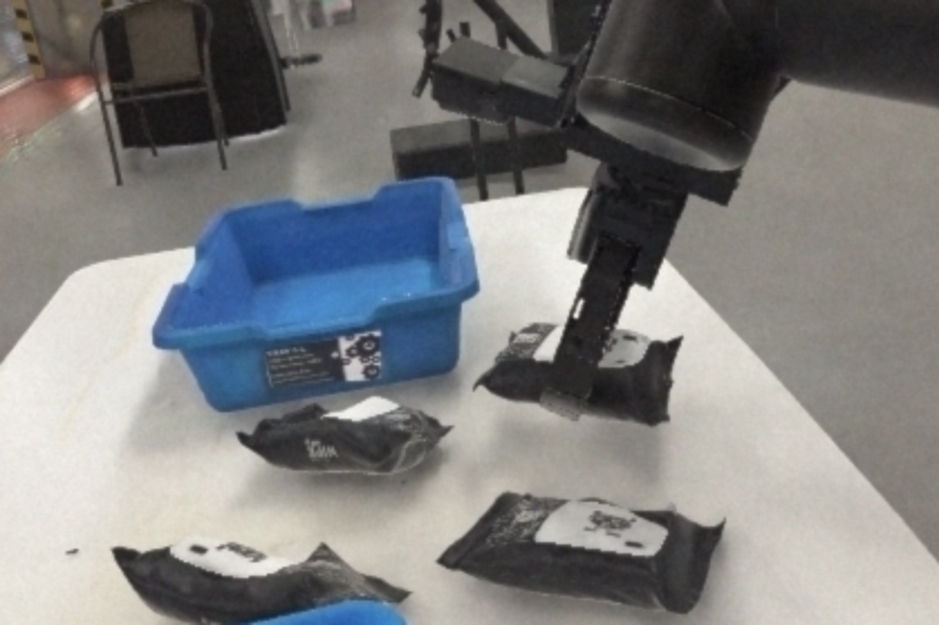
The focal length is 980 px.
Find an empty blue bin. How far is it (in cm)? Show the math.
Pixel: (240, 334)
Opposite edges: (154, 322), (476, 267)
Size in pixels = sqrt((476 - 154)^2 + (322 - 267)^2) = 327 px
Physical size ≈ 23.5 cm
Distance = focal length * physical size / size in pixels = 980 * 23.5 / 327 = 70.4 cm
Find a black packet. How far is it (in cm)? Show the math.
Pixel: (386, 437)
Opposite edges: (237, 435), (445, 435)
Size in pixels = 445 - 237 = 208 px
Physical size ≈ 13.0 cm
Distance = focal length * physical size / size in pixels = 980 * 13.0 / 208 = 61.2 cm
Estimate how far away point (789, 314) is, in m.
2.540
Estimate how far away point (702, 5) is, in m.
0.365
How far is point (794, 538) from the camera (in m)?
0.534
